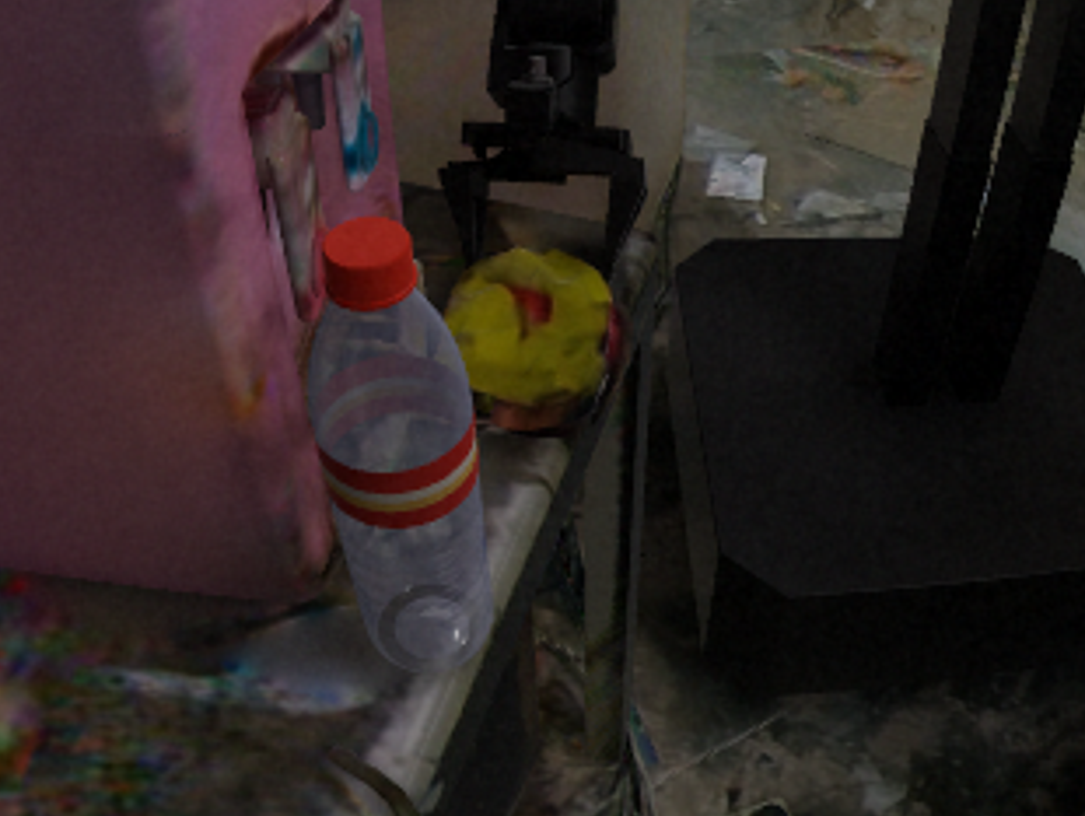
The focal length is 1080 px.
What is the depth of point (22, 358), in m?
0.390
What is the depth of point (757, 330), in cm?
137.2
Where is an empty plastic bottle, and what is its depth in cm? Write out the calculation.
Location: (418, 530)
Edge pixels: (329, 496), (478, 471)
Size in the image = √((478 - 329)² + (496 - 471)²) = 151 px
True size ≈ 5.8 cm
Distance = focal length · true size / size in the image = 1080 · 5.8 / 151 = 41.5 cm
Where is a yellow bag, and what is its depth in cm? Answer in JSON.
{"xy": [533, 372], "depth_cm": 57.4}
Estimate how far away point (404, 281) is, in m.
0.347
